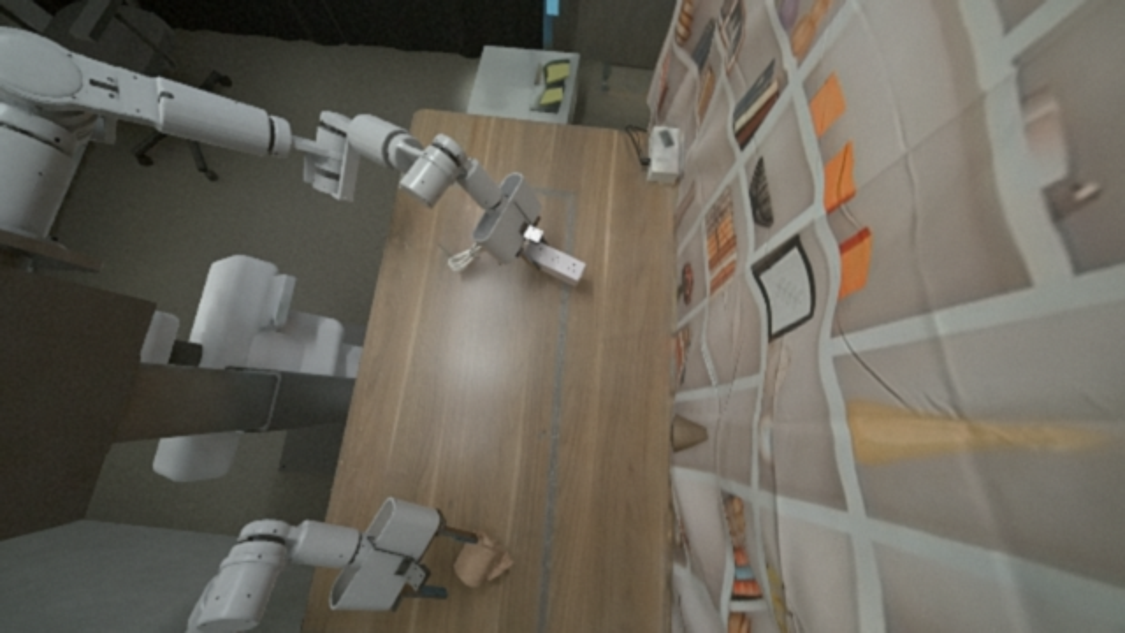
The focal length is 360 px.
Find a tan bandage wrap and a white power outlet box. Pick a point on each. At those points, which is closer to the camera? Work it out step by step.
Tan bandage wrap: at (482, 567), depth ≈ 70.3 cm
White power outlet box: at (670, 148), depth ≈ 94.0 cm
Compare the depths: 70.3 < 94.0
Closer: tan bandage wrap
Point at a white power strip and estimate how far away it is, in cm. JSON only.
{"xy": [552, 266], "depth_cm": 81.4}
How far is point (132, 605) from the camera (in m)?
1.06
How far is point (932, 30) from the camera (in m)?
0.29
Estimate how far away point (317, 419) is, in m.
0.97
